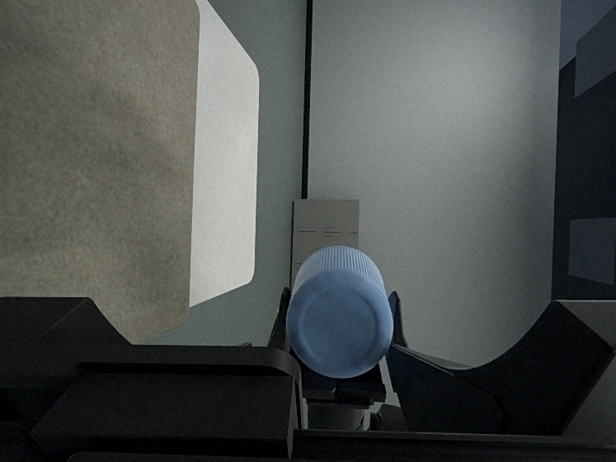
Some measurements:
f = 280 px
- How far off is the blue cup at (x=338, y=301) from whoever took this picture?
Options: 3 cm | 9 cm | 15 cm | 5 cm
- 15 cm
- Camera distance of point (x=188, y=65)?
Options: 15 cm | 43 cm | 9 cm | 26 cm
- 43 cm
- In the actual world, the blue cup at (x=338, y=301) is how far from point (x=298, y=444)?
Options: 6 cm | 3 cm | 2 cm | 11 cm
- 11 cm
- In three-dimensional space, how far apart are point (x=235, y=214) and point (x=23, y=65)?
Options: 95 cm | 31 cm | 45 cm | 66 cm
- 45 cm
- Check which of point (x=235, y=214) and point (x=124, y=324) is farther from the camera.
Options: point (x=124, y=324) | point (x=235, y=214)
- point (x=235, y=214)
